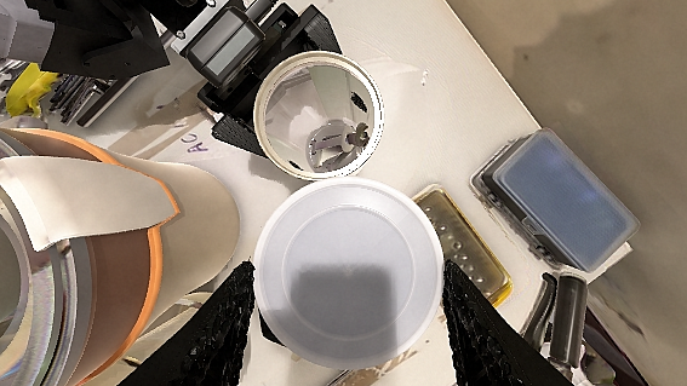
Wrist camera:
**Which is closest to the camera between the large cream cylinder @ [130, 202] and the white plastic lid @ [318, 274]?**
The white plastic lid.

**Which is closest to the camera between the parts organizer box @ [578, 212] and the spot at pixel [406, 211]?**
The spot at pixel [406, 211].

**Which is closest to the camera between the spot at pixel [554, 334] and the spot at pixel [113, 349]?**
The spot at pixel [113, 349].

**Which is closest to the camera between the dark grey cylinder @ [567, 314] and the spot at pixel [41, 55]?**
The spot at pixel [41, 55].

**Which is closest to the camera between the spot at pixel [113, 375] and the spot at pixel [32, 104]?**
The spot at pixel [113, 375].

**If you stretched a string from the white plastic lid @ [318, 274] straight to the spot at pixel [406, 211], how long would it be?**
Around 5.0 cm.

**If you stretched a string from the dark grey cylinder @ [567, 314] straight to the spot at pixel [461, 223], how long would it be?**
Around 16.1 cm.

